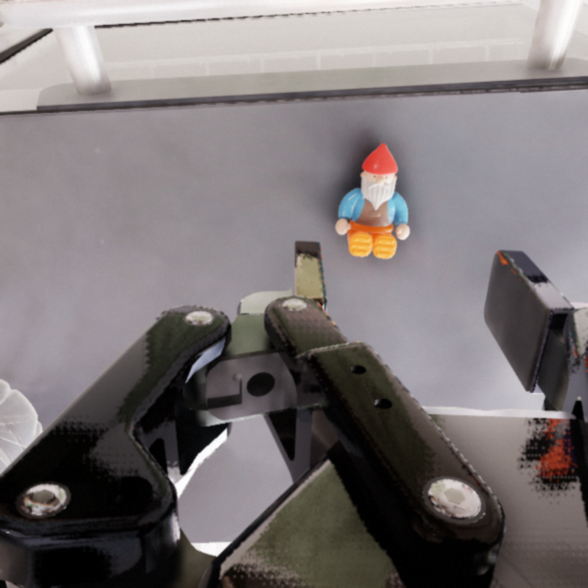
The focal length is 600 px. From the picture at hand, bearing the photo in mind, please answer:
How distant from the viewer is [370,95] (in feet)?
0.647

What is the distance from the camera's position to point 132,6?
180 mm

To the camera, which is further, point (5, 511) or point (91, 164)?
point (91, 164)

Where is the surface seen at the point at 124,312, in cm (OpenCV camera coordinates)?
(-6.5, 0.7, 23.2)

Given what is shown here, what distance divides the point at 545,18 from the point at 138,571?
0.197 meters

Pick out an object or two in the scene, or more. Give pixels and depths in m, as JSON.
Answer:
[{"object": "small toy", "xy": [365, 209], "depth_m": 0.204}]

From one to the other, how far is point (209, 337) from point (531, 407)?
0.606 feet

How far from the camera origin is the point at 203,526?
0.920ft

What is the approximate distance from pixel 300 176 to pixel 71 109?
0.079 meters

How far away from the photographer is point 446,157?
205 millimetres

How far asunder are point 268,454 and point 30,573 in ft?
0.644

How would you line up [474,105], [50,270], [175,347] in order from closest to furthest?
[175,347] → [474,105] → [50,270]

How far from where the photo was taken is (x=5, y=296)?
229mm

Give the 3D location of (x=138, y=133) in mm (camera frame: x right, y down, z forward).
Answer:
(-52, -54, 202)

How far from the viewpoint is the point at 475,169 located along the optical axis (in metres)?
0.206

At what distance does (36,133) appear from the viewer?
0.203 meters

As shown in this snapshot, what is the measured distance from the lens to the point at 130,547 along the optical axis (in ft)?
0.230

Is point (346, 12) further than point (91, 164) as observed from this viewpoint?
Yes
